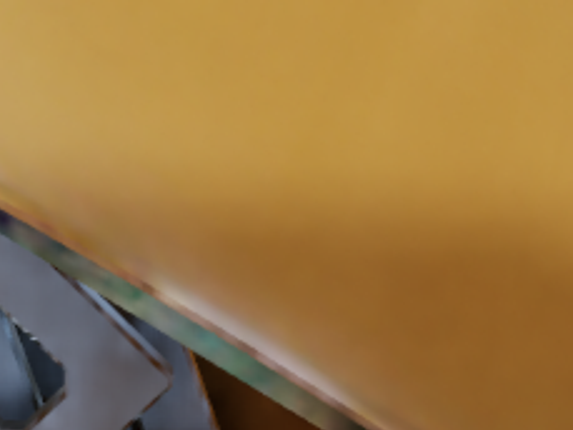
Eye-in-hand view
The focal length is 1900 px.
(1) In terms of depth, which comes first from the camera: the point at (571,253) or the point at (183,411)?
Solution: Closer: the point at (571,253)
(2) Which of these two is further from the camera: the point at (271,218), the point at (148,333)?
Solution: It's the point at (148,333).
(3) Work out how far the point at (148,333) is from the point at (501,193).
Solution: Around 68 mm, point to point.
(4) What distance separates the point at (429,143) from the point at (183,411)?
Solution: Approximately 71 mm.
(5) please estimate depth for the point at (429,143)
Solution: Roughly 187 mm.
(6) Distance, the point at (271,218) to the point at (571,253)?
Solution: About 32 mm apart.
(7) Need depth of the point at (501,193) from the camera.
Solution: It's 188 mm away.
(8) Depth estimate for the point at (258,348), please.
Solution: I'd say 169 mm.
